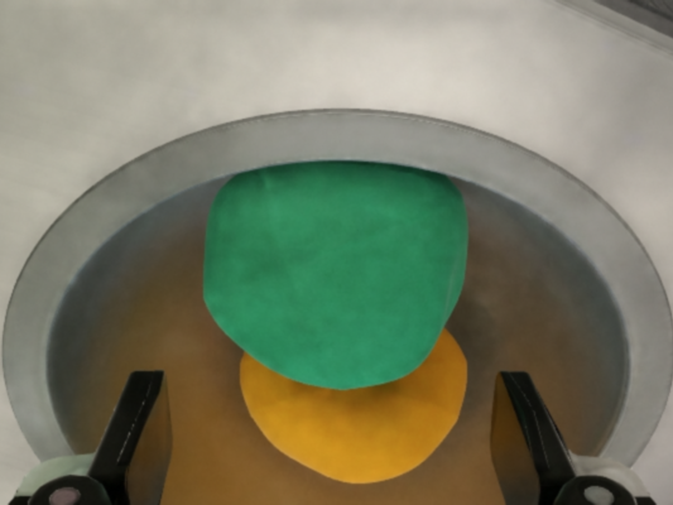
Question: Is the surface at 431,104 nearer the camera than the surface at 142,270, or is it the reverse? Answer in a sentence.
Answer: Of the surface at 142,270 and the surface at 431,104, the one nearer the lens is the surface at 431,104.

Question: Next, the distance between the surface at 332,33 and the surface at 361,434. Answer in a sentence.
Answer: The real-world distance between the surface at 332,33 and the surface at 361,434 is approximately 10.8 cm.

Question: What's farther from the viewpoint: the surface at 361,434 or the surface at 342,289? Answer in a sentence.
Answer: Of the surface at 361,434 and the surface at 342,289, the more distant from the viewpoint is the surface at 361,434.

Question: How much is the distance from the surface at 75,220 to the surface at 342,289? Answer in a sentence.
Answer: distance from the surface at 75,220 to the surface at 342,289 is roughly 5.9 cm

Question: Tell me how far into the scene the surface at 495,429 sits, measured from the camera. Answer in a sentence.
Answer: Relative to the camera, the surface at 495,429 sits at a depth of 17.2 cm.

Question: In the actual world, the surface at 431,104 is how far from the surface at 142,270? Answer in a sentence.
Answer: The real-world distance between the surface at 431,104 and the surface at 142,270 is approximately 10.6 cm.

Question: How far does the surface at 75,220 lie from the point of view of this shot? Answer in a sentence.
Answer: The surface at 75,220 sits 17.4 cm from the camera.

